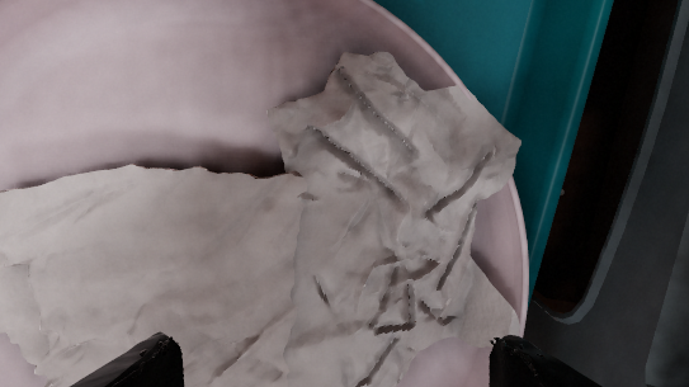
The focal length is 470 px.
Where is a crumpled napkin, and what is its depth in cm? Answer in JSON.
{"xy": [393, 255], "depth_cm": 13.2}
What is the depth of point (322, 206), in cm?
13.6
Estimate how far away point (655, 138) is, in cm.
11.6
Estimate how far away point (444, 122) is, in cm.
12.9
